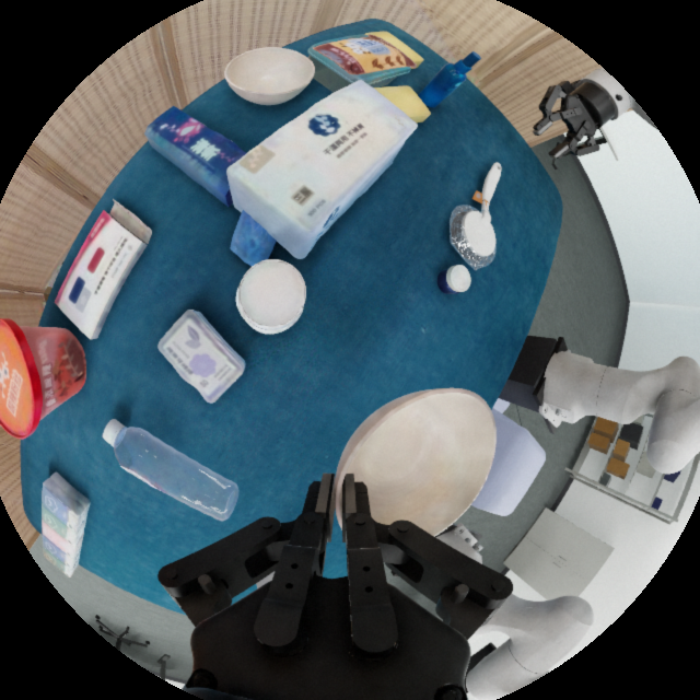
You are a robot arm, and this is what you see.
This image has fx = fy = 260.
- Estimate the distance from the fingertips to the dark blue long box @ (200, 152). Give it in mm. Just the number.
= 336
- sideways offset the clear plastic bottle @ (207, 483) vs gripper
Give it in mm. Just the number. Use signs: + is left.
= 155
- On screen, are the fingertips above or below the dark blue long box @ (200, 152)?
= below
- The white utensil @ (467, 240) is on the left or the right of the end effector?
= right
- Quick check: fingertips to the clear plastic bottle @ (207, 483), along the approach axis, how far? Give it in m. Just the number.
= 0.095
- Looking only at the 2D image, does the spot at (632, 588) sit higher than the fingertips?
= no
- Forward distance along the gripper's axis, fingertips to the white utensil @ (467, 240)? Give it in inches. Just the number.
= 8.3
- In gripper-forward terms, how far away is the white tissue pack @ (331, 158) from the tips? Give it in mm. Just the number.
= 90
